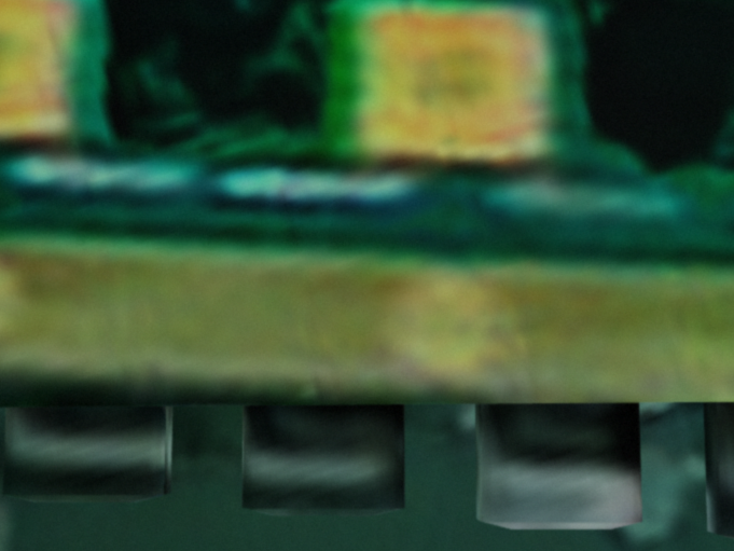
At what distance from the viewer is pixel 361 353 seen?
10.0 cm

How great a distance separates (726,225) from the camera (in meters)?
0.102

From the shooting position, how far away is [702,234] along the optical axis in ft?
0.334

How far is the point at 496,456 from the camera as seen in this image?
102mm

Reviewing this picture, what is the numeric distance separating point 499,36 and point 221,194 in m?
0.030

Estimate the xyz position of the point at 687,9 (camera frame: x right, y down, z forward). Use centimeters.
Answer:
(3.0, -2.5, 10.4)

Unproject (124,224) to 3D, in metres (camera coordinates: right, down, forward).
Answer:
(-0.022, -0.005, 0.101)

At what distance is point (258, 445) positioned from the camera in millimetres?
102

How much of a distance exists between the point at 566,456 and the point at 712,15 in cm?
4.3

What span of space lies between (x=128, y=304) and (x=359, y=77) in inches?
1.16

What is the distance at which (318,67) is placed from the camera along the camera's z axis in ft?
0.337

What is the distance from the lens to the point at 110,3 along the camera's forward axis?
103 millimetres

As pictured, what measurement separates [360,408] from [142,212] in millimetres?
27

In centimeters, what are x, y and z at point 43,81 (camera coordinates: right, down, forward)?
(-3.0, -1.8, 10.2)

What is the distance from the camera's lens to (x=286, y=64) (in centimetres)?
10.3

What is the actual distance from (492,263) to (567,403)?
1.5 centimetres

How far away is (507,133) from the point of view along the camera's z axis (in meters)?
0.102
